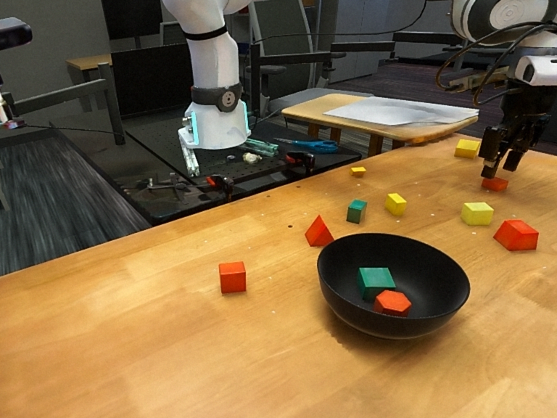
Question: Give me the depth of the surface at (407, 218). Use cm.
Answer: 72.5 cm.

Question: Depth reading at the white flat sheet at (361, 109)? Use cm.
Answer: 128.6 cm.

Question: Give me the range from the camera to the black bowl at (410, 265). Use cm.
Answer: 54.5 cm.

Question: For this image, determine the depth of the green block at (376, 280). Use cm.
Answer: 51.2 cm.

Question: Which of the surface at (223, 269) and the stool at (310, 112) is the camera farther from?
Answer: The stool at (310, 112).

